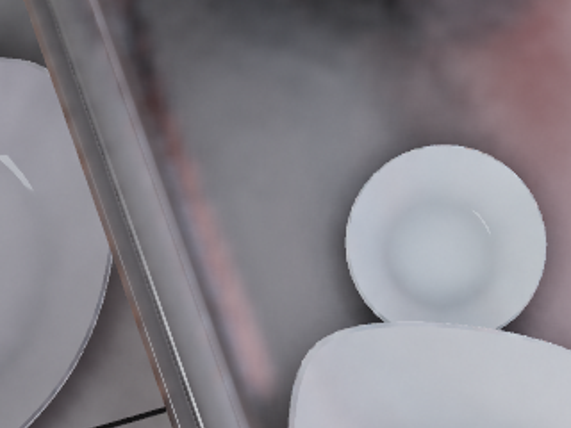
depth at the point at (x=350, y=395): 68.3 centimetres
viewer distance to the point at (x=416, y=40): 72.7 centimetres
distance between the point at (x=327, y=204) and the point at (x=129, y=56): 9.0 centimetres
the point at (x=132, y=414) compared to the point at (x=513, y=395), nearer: the point at (x=513, y=395)
